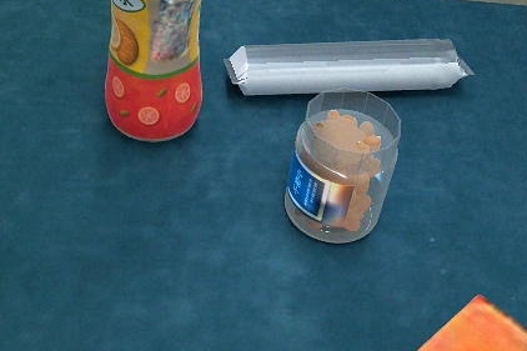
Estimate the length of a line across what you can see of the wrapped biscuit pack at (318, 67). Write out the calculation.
True span ≈ 19.1 cm
Opposite edges: (227, 70), (465, 63)
Span in pixels = √((465 − 227)² + (70 − 63)²) = 238 px
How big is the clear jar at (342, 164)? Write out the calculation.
True span ≈ 10.1 cm
Opposite edges: (323, 240), (361, 90)
Span in pixels = √((361 − 323)² + (240 − 90)²) = 155 px
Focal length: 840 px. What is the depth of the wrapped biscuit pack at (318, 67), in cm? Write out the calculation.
Depth = focal length × true span ÷ span in pixels = 840 × 19.1 ÷ 238 = 67.4 cm
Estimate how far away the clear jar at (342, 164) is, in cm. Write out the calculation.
Depth = focal length × true span ÷ span in pixels = 840 × 10.1 ÷ 155 = 54.7 cm
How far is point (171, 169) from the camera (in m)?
0.58
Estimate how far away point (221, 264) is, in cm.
53.0
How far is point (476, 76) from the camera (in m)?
0.72
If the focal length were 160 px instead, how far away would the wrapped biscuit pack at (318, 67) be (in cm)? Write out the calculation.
Depth = focal length × true span ÷ span in pixels = 160 × 19.1 ÷ 238 = 12.8 cm
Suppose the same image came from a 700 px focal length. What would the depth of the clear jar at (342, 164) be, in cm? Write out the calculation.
Depth = focal length × true span ÷ span in pixels = 700 × 10.1 ÷ 155 = 45.6 cm
